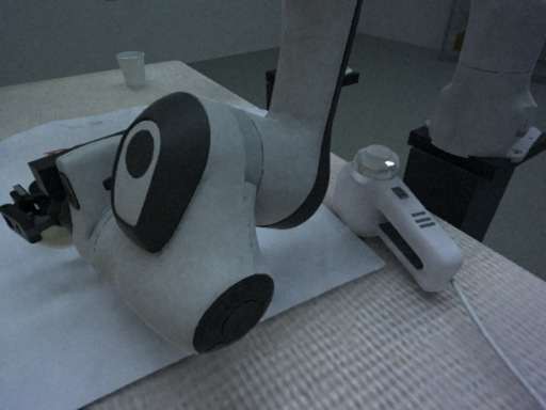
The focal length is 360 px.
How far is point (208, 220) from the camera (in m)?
0.23
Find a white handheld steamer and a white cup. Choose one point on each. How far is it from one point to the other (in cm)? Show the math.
White handheld steamer: pixel (412, 229), depth ≈ 38.7 cm
White cup: pixel (130, 64), depth ≈ 94.3 cm
Difference in the image plane ≈ 65.7 cm
Depth difference = 94.3 - 38.7 = 55.6 cm
Distance = √(difference in the image plane² + depth difference²) = √(65.7² + 55.6²) = 86.1 cm
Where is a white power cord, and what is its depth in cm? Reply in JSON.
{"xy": [487, 335], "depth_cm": 32.8}
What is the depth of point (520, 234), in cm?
157.6
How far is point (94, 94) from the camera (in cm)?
95.7
